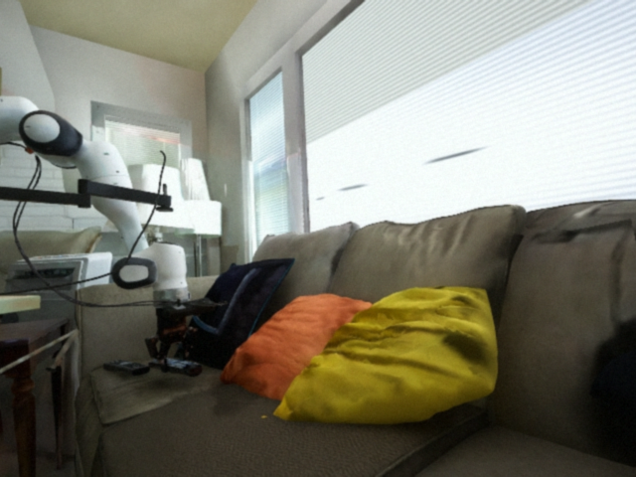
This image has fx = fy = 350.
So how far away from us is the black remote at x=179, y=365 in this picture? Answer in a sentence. The black remote at x=179, y=365 lies at roughly 96.1 cm from the camera.
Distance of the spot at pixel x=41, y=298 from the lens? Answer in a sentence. The image puts the spot at pixel x=41, y=298 at a depth of 156.8 cm.
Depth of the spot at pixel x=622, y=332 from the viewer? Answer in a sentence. The z-distance from the camera to the spot at pixel x=622, y=332 is 48.5 cm.
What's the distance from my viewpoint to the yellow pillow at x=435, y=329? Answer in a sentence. Along the camera's viewing axis, the yellow pillow at x=435, y=329 is 60.0 cm out.
